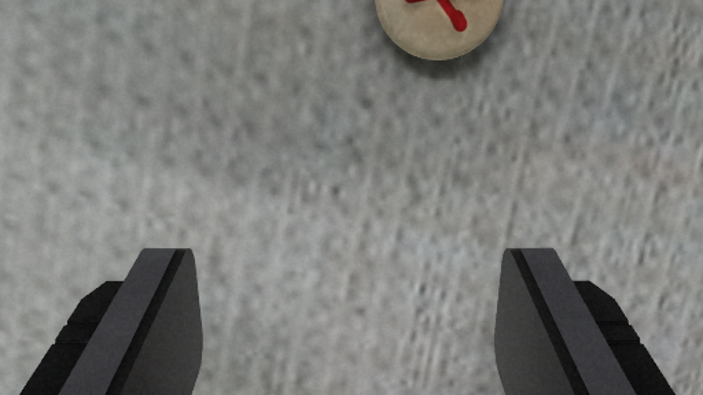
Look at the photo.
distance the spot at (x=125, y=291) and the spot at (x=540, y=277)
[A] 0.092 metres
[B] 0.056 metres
[B] 0.056 metres
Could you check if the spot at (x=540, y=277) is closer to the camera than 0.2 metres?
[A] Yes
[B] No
[A] Yes
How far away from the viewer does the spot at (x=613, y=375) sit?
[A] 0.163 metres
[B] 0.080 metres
[B] 0.080 metres
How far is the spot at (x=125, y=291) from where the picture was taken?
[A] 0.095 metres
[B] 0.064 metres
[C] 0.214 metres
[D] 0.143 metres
[A] 0.095 metres
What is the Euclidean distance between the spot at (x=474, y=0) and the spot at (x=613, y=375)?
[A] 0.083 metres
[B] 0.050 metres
[A] 0.083 metres
